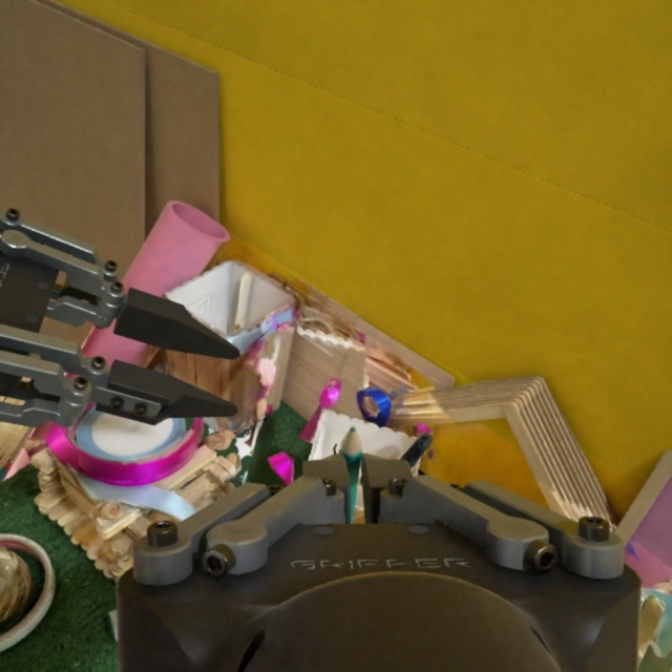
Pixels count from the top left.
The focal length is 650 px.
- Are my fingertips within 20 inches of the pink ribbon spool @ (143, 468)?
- Yes.
